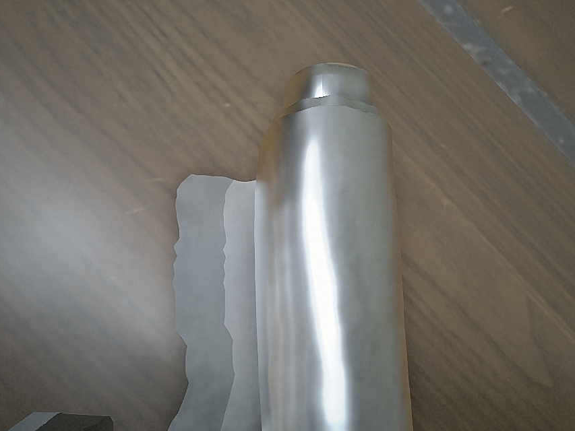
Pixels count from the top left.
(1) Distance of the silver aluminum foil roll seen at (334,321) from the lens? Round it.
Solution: about 12 centimeters
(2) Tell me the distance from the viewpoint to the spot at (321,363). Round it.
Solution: about 12 centimeters
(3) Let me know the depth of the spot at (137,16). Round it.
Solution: about 19 centimeters
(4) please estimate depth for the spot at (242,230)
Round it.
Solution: about 17 centimeters
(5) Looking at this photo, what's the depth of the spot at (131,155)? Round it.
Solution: about 17 centimeters
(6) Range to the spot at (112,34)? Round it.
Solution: about 18 centimeters
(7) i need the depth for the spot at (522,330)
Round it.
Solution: about 19 centimeters
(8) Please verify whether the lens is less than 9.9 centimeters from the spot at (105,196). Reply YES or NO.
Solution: NO
